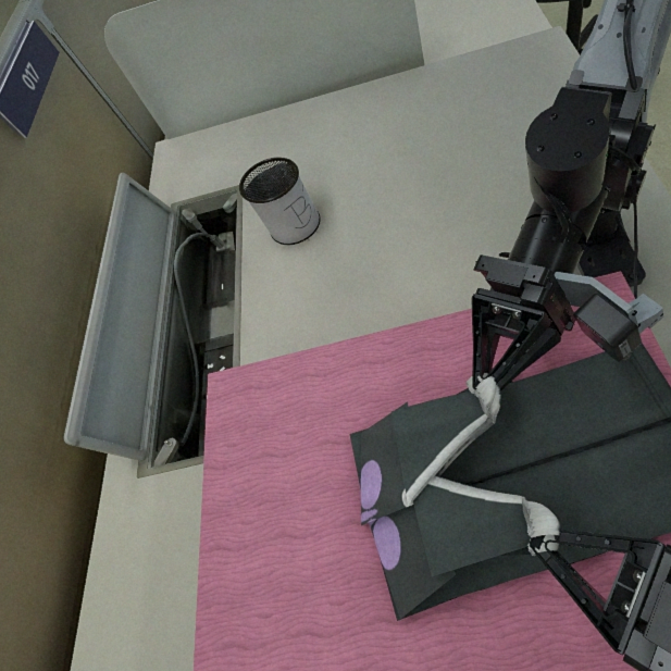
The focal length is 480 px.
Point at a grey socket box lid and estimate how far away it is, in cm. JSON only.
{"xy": [114, 342], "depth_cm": 65.5}
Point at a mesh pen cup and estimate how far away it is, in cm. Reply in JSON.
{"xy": [298, 219], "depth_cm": 73.3}
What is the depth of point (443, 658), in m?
0.370
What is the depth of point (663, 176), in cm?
164.7
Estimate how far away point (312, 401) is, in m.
0.500
